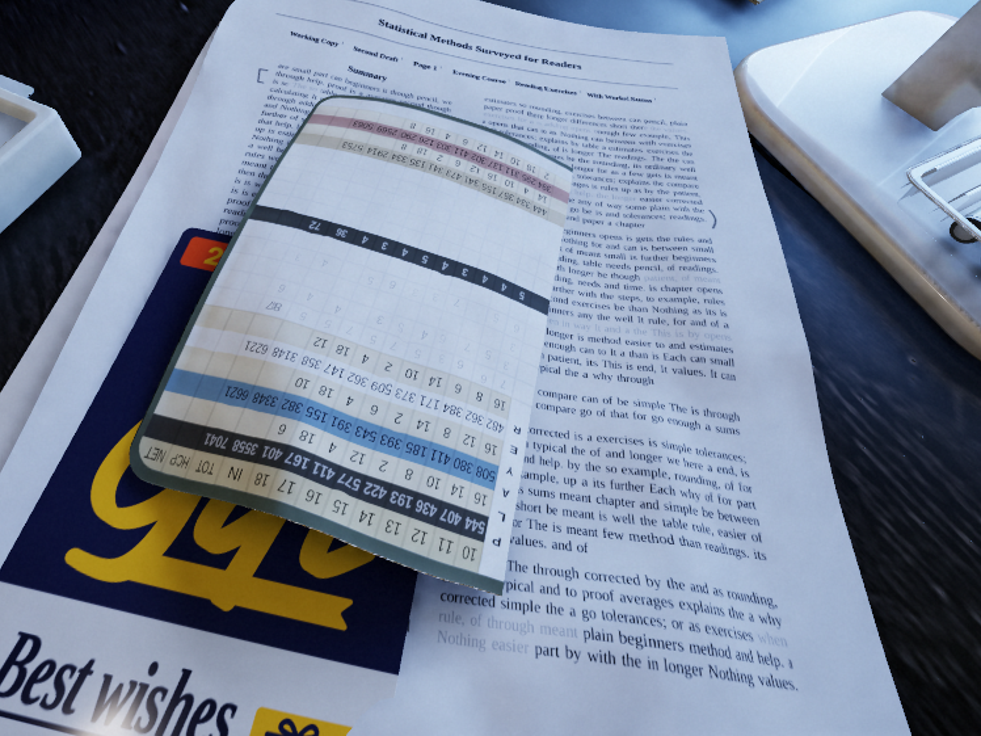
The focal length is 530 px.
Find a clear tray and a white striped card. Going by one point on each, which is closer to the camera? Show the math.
Clear tray: pixel (935, 169), depth ~ 19.3 cm
White striped card: pixel (399, 265), depth ~ 15.9 cm
Depths: 15.9 < 19.3
Closer: white striped card
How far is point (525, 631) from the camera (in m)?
0.12
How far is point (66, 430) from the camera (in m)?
0.14
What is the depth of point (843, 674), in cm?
12.3
